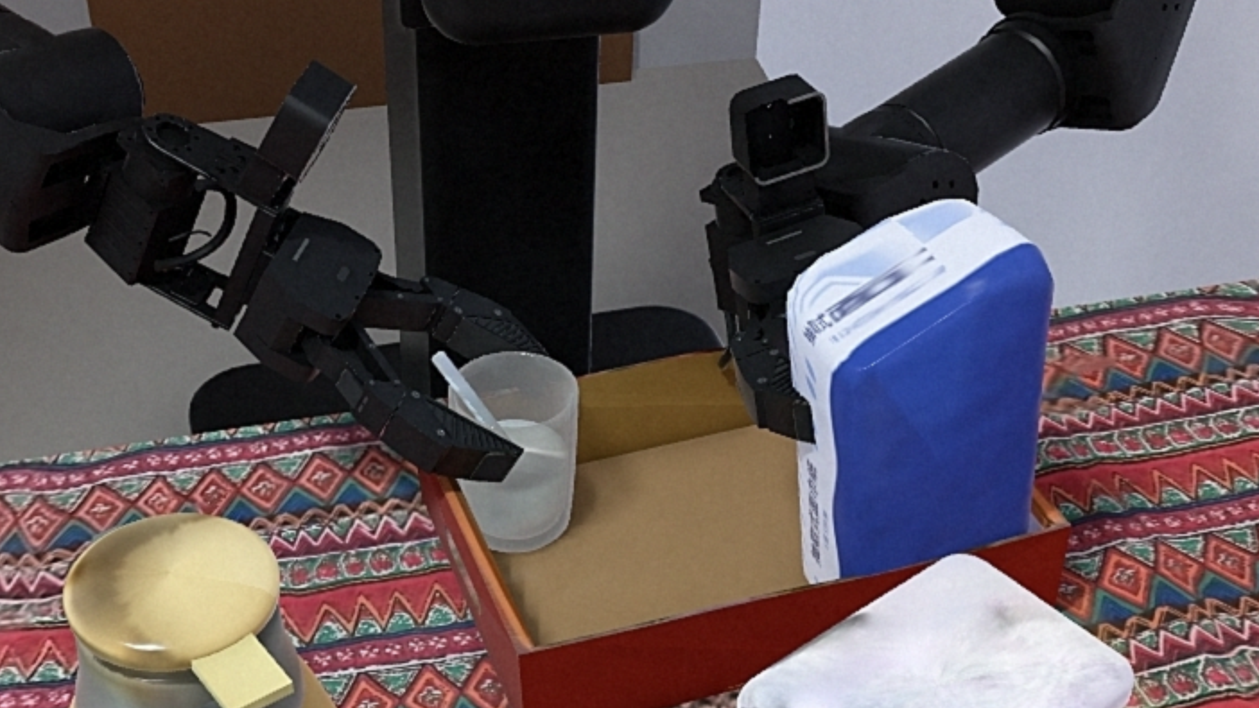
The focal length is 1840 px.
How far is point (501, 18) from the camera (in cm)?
123.2
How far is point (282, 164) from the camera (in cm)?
98.6
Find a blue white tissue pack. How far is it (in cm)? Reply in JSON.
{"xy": [938, 293], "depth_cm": 89.2}
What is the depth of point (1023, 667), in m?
0.867
